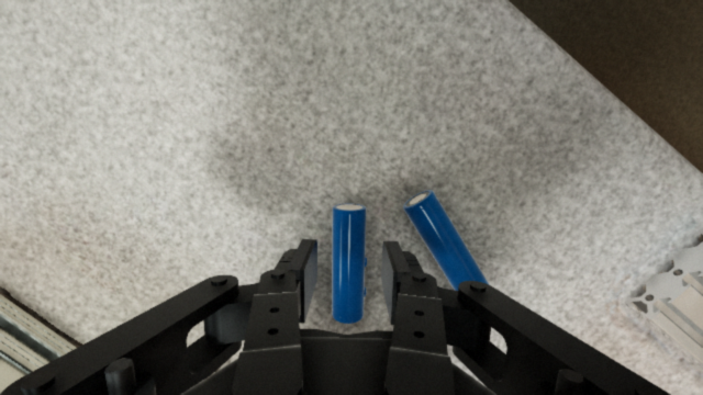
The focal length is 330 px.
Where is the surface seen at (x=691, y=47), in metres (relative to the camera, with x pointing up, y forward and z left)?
(0.387, 0.842, -0.878)

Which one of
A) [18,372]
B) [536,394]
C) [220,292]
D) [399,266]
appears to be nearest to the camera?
[536,394]

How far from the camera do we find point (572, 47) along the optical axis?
84.7 cm

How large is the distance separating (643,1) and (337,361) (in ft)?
3.86

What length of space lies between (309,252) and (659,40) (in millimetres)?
1155

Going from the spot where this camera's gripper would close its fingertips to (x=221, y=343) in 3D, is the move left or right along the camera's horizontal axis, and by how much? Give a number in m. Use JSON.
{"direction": "left", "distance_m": 0.041}

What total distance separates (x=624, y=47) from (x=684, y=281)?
3.131 feet

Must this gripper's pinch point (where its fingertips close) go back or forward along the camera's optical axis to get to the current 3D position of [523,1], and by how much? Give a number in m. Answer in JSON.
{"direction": "forward", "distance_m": 0.673}

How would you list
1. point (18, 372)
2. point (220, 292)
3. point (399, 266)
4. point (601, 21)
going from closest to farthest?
1. point (220, 292)
2. point (399, 266)
3. point (18, 372)
4. point (601, 21)

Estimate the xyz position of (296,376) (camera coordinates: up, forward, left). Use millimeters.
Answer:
(-32, 58, 10)

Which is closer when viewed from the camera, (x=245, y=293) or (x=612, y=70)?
(x=245, y=293)

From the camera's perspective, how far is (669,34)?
2.744 ft

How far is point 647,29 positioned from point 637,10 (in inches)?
2.15

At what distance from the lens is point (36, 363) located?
18.4 cm

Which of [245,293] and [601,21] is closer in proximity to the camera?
[245,293]

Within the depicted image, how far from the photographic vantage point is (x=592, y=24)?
0.83 meters

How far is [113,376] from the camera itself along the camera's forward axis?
0.07 metres

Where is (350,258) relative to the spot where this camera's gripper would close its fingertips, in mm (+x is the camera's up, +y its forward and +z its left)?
(0, 17, -1)

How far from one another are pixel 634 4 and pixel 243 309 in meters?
1.16

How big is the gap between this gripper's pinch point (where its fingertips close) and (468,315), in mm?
62

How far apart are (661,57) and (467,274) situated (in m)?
1.09

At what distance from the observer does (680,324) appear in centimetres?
18.3

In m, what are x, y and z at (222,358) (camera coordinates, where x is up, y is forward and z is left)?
(-0.051, 0.104, 0.041)

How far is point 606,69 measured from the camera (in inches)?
33.74

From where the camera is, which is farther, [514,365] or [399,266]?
[399,266]

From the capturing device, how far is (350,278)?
0.17 metres

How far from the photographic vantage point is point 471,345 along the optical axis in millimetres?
106
